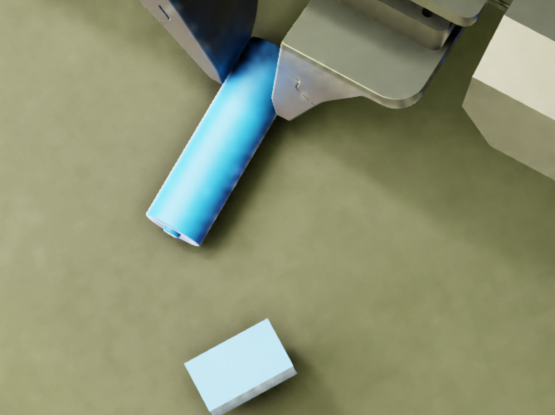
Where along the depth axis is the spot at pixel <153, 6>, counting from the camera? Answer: 16.1 inches.
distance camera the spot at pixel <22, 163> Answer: 18.2 inches.
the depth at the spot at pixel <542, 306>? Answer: 17.6 inches.
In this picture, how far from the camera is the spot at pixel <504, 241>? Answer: 17.7 inches.
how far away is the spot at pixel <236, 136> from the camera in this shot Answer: 17.5 inches.
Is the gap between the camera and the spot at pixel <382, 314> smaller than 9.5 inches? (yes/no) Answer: No.
